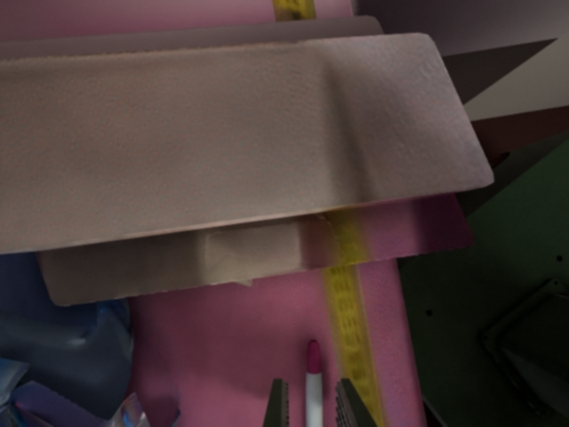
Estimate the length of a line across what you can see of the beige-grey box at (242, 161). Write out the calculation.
Actual size ≈ 13.2 cm
Endpoints: (233, 25), (251, 279)
Apparent size = √((251 − 233)² + (279 − 25)²) = 255 px
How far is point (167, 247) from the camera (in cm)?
16.8
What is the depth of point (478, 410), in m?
0.606
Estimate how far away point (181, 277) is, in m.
0.167
